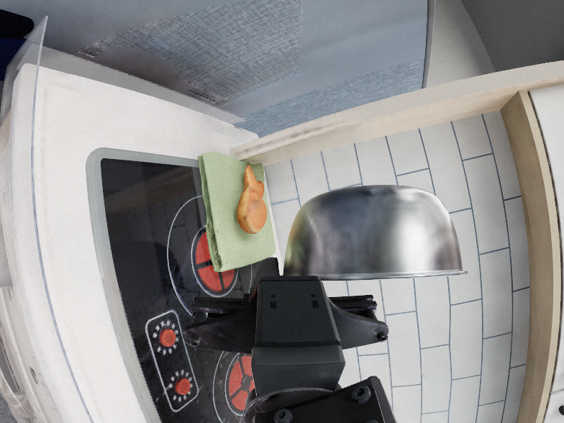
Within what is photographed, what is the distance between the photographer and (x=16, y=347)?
0.149 metres

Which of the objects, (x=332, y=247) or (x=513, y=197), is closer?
(x=332, y=247)

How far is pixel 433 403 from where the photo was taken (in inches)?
11.03

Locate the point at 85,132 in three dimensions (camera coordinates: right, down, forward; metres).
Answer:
(-0.116, -0.046, 0.144)

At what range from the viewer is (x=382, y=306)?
30.6 cm

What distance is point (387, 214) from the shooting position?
0.445 feet

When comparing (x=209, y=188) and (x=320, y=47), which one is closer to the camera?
(x=209, y=188)

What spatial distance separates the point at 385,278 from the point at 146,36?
0.904 feet

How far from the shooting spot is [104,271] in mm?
139

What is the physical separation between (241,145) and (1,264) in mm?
232

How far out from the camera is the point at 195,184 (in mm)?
227

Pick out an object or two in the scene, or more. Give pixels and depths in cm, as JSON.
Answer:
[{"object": "silver metal bowl", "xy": [348, 234], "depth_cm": 13.8}, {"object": "orange fish", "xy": [249, 200], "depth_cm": 25.3}]

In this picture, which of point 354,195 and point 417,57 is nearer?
point 354,195

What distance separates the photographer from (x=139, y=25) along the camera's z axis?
20.4 centimetres

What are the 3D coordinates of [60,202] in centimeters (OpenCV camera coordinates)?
(-11.5, -0.4, 12.5)

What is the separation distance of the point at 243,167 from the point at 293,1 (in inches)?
6.62

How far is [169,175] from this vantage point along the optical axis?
20.1cm

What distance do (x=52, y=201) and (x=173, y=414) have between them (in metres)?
0.149
